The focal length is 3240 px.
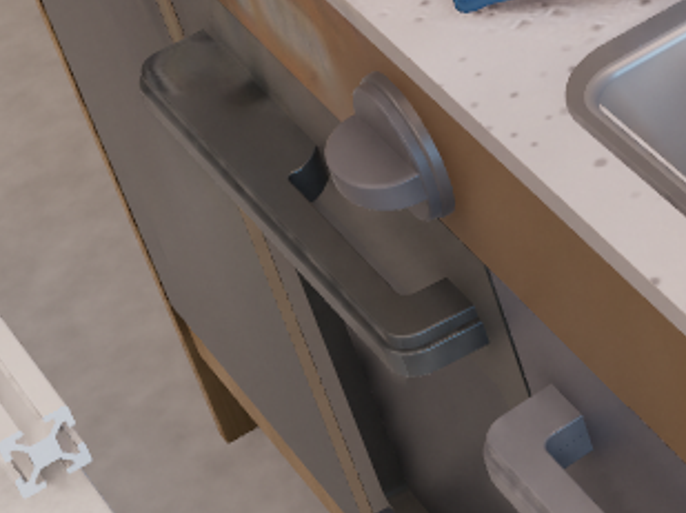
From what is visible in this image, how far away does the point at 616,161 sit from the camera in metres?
0.970

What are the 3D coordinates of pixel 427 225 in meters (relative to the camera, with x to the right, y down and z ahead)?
(0.030, -0.011, 1.148)

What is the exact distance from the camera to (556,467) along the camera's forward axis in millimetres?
1070

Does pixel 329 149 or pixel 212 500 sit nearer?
pixel 329 149

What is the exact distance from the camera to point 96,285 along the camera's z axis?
6.621 feet

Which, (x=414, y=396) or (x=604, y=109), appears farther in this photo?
(x=414, y=396)

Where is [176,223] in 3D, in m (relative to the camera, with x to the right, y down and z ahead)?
(-0.084, -0.017, 1.636)

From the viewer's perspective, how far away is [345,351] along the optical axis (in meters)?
1.446

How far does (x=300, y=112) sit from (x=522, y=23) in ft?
0.714

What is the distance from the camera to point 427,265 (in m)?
1.180

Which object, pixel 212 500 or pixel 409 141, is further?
pixel 212 500

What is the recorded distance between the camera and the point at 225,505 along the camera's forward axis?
5.998ft

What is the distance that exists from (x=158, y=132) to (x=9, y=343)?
0.717m

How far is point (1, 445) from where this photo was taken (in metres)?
0.807

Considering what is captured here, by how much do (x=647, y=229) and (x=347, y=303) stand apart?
0.825 ft

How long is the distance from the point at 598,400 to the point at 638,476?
1.11 inches

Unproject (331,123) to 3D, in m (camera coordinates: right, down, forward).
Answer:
(-0.004, -0.050, 1.203)

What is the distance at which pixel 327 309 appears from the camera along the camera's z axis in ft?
4.693

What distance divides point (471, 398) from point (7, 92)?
0.984 m

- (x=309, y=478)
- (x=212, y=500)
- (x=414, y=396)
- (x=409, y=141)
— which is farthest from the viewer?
(x=212, y=500)

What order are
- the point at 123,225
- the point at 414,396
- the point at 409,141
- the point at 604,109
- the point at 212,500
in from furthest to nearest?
the point at 123,225
the point at 212,500
the point at 414,396
the point at 409,141
the point at 604,109

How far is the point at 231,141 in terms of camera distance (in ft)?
4.144

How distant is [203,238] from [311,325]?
6.23 inches
